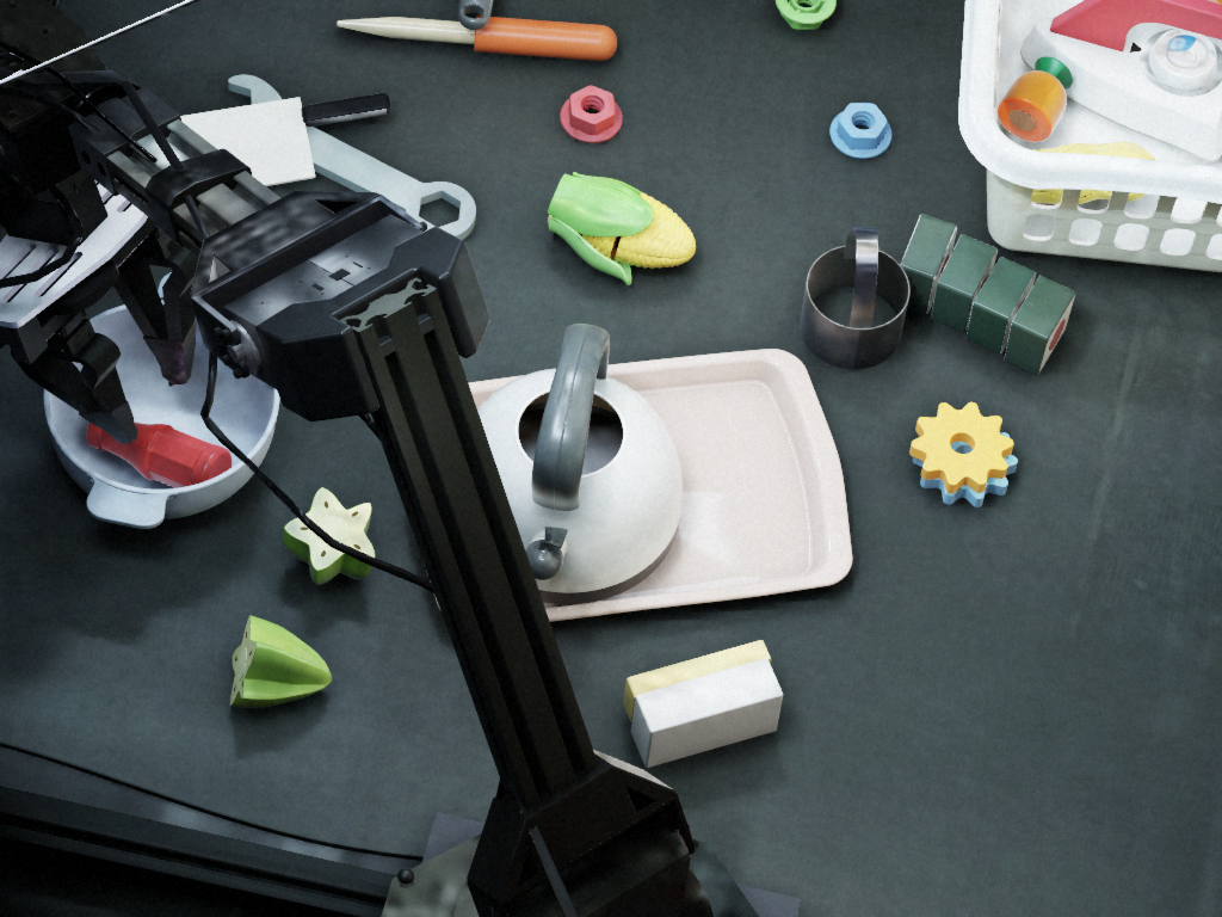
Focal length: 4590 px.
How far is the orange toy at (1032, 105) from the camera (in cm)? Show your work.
True span ≈ 4.7 cm
Edges: (1014, 134), (1061, 63)
Span in pixels = √((1061 − 1014)² + (134 − 63)²) = 85 px
Distance = focal length × true span / span in pixels = 4590 × 4.7 / 85 = 253.8 cm
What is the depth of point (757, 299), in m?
2.471
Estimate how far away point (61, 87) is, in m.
2.109
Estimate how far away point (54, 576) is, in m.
2.347
